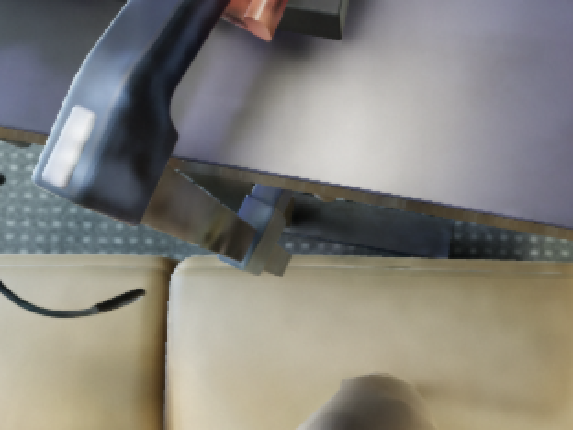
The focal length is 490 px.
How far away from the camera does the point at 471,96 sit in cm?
14.3

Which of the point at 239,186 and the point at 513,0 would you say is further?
the point at 239,186

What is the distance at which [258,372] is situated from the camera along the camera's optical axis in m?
0.408

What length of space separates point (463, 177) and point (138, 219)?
89 millimetres

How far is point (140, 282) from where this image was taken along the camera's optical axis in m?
0.455

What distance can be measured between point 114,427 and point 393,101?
1.277 feet

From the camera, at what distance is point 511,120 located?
14.0 centimetres

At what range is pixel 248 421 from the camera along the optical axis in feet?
1.332

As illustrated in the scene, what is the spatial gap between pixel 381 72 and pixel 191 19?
2.13 inches

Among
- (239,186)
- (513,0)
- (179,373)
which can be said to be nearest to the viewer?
(513,0)

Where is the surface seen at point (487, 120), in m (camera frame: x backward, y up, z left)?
(-0.141, 0.027, -0.059)

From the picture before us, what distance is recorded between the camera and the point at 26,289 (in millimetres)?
455

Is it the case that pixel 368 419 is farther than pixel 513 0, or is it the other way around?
pixel 368 419

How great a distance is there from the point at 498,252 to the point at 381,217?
0.231 m

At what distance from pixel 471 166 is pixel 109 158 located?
9.3 centimetres

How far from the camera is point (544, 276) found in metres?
0.403

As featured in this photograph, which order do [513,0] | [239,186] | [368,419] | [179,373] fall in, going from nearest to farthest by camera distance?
[513,0]
[368,419]
[179,373]
[239,186]

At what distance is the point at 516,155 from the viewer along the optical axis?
137 millimetres

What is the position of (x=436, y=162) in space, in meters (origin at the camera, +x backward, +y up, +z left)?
(-0.141, 0.015, -0.044)

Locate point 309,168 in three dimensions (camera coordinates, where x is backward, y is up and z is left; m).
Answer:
(-0.146, 0.013, -0.008)

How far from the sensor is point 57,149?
111 mm

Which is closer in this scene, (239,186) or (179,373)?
(179,373)

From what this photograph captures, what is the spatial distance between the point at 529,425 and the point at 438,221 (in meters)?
0.475
